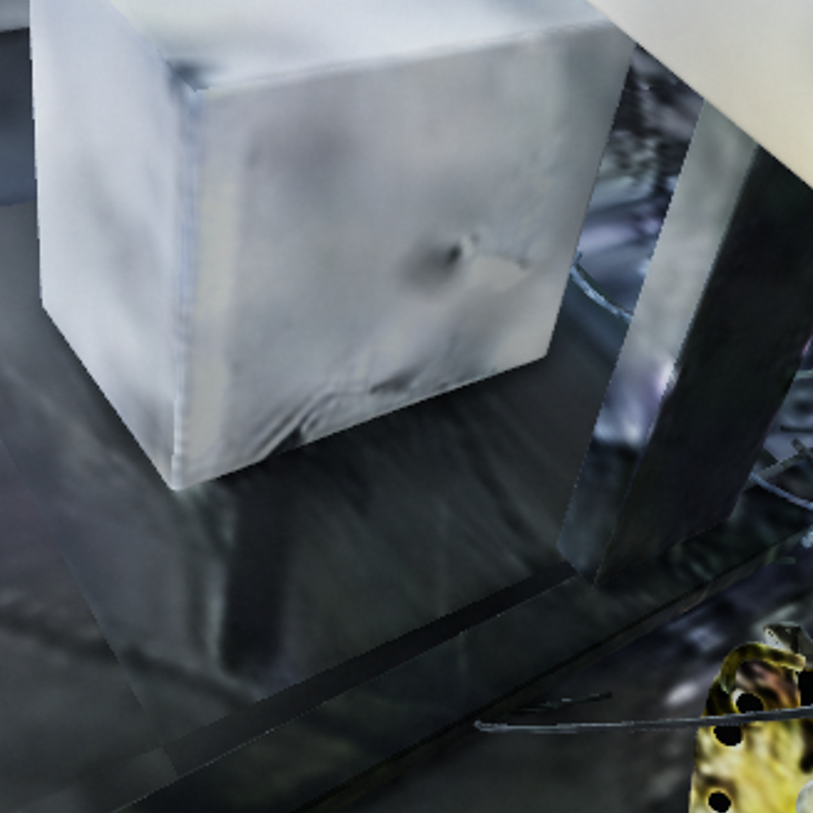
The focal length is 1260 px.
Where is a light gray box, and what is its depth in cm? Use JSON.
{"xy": [319, 180], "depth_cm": 89.3}
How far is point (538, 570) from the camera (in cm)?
103.7
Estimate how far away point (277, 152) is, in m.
0.85
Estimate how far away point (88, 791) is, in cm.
81.1
